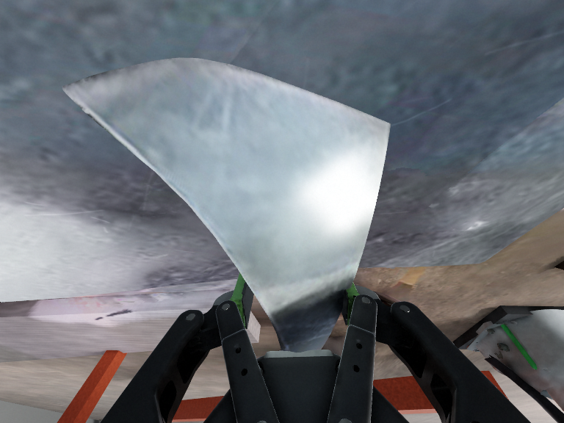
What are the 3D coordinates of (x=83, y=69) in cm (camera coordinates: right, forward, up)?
(-18.2, 16.5, 13.0)

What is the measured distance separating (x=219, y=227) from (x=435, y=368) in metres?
0.11

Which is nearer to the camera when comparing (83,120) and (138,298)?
(83,120)

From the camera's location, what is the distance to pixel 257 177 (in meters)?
0.09

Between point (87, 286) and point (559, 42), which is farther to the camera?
point (87, 286)

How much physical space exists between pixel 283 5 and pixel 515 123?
0.23 meters

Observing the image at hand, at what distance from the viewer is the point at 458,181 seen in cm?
20.9

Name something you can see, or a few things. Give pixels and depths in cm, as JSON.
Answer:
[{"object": "small silver metal offcut", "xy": [291, 154], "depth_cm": 9.3}]

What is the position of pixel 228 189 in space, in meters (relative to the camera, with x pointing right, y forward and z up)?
(-0.025, 0.086, 0.010)

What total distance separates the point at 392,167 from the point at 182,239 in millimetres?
318

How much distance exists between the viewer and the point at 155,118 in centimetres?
8.4

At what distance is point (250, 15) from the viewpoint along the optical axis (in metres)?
0.14

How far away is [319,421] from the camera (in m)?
0.06

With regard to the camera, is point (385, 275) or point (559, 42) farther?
point (385, 275)

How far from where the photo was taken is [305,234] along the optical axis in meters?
0.10

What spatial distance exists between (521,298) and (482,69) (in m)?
0.50

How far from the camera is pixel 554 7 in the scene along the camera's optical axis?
12.1 cm

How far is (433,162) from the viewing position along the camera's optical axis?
7.73 inches
